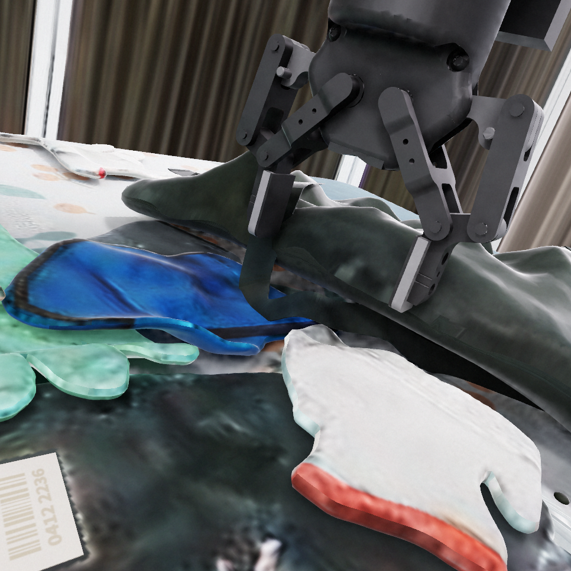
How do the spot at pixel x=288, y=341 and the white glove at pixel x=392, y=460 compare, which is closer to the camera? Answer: The white glove at pixel x=392, y=460 is closer to the camera.
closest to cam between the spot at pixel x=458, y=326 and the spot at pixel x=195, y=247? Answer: Closer: the spot at pixel x=458, y=326
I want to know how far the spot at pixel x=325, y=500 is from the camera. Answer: The depth is 14.8 cm.
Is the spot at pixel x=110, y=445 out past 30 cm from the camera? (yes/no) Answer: No
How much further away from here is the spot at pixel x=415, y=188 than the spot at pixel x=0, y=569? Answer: It's 10.2 cm deeper.
